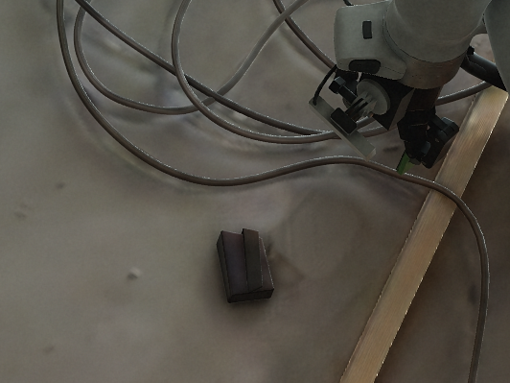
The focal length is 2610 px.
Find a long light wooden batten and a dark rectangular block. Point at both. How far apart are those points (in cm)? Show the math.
Long light wooden batten: at (392, 299), depth ≈ 278.9 cm
Dark rectangular block: at (236, 259), depth ≈ 276.8 cm
Offset across the image ≈ 17.1 cm
Depth offset = 278.9 - 276.8 = 2.1 cm
Straight-line distance = sqrt(offset across the image^2 + depth offset^2) = sqrt(17.1^2 + 2.1^2) = 17.2 cm
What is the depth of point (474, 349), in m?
2.791
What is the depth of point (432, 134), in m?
2.631
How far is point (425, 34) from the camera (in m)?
2.487
